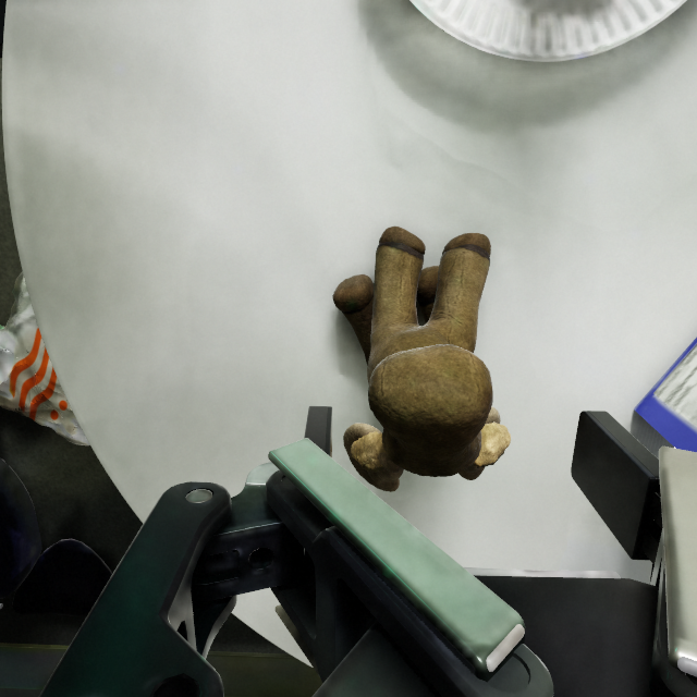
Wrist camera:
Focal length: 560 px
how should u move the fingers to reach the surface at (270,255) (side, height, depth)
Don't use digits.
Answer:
left: seventy-nine millimetres, then up: sixteen millimetres, then forward: two hundred twenty-two millimetres
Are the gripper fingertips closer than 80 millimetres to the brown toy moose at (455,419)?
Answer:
yes
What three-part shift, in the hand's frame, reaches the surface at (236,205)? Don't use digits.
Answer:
left: one hundred one millimetres, then up: forty-nine millimetres, then forward: two hundred twenty-three millimetres
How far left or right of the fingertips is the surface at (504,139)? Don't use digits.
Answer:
right: seventy millimetres
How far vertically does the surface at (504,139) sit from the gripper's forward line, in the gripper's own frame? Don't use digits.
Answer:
up: eighty-nine millimetres
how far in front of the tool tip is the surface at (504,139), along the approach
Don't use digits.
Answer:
two hundred twenty-three millimetres
